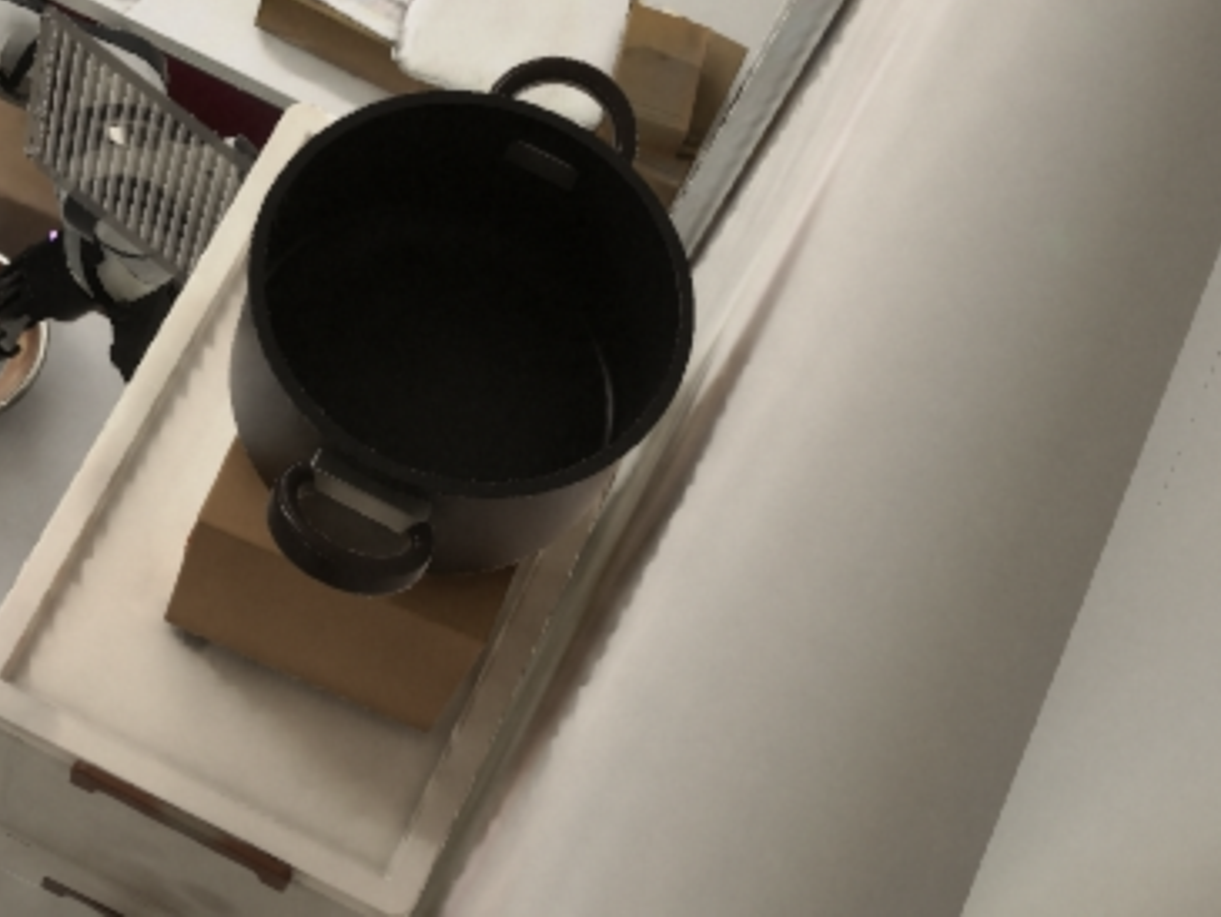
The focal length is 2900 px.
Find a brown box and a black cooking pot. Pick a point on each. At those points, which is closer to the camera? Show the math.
Brown box: at (282, 21), depth ≈ 285.7 cm
Black cooking pot: at (416, 249), depth ≈ 169.9 cm
Depths: 169.9 < 285.7
Closer: black cooking pot
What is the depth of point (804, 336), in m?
1.318
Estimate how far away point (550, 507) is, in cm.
154.6
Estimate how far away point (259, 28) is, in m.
2.885
